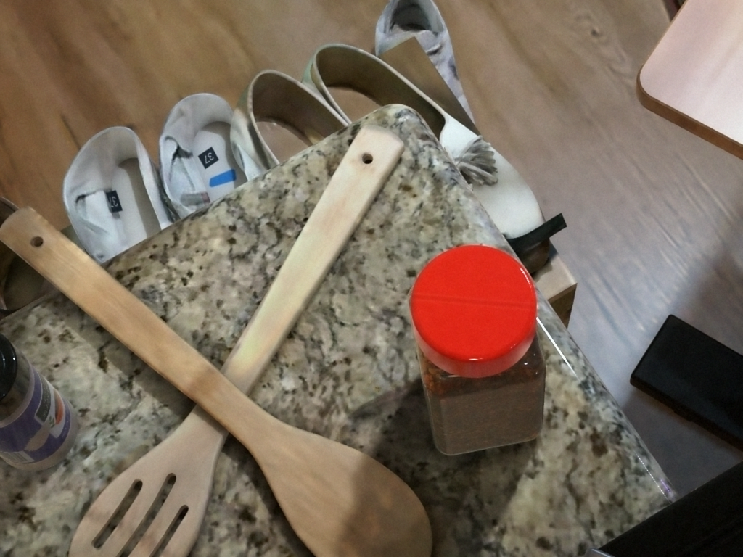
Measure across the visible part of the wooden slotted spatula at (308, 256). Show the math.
Real span: about 2.4 cm
Opposite edges: (292, 246), (329, 269)
Span in pixels = sqrt((329 - 292)^2 + (269 - 246)^2) = 44 px
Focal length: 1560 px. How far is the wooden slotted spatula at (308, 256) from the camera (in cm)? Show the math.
Distance = focal length * real span / span in pixels = 1560 * 2.4 / 44 = 85.1 cm
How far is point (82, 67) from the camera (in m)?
1.902
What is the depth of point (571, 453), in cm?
80.4
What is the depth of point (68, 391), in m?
0.841
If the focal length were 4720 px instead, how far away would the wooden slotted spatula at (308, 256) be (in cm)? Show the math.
Distance = focal length * real span / span in pixels = 4720 * 2.4 / 44 = 257.5 cm
